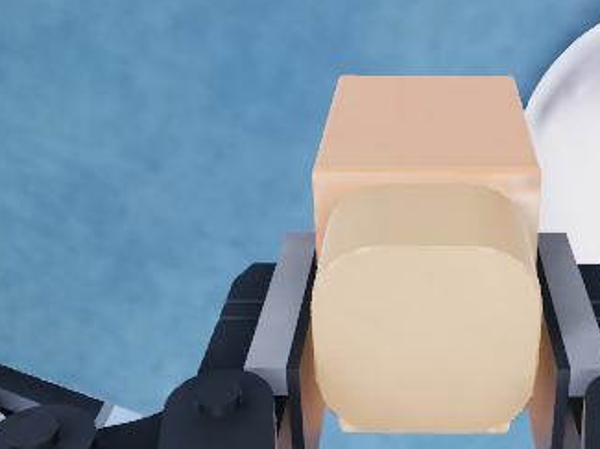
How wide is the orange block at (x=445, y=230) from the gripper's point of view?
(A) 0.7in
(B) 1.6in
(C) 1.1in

(C) 1.1in

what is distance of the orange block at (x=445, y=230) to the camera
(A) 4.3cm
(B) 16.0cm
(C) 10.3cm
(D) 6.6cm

(C) 10.3cm

